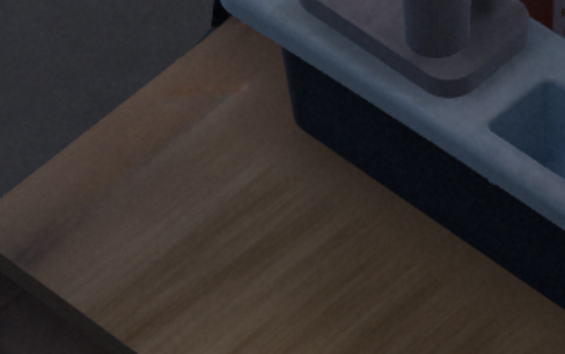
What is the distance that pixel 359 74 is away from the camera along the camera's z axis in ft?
6.06

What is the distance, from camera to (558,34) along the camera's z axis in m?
1.90

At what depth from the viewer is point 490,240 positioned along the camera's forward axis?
6.164 ft

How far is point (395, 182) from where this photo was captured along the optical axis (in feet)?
6.26

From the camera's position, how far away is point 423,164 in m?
1.88

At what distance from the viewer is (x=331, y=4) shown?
6.093 ft

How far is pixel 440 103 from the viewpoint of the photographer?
1.83m

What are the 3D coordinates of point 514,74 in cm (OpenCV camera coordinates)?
(8.9, -3.9, 184.4)

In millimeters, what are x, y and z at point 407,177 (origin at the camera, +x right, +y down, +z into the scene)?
(49, 0, 1896)

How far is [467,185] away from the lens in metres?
1.86

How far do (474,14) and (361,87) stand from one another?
0.169 feet

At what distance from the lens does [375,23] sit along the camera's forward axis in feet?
6.07

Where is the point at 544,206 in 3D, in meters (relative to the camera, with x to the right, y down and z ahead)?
(0.098, 0.011, 1.808)
